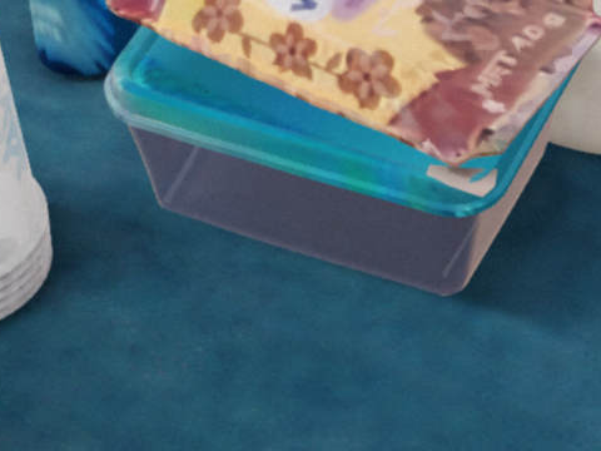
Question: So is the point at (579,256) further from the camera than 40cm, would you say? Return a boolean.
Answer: True

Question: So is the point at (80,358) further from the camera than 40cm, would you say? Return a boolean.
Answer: True

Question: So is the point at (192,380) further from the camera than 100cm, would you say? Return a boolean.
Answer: False

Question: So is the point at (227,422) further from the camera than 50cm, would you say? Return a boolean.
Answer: True

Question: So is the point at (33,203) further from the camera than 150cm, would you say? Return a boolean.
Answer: False

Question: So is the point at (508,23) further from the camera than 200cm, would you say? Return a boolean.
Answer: False

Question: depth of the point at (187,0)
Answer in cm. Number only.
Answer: 83

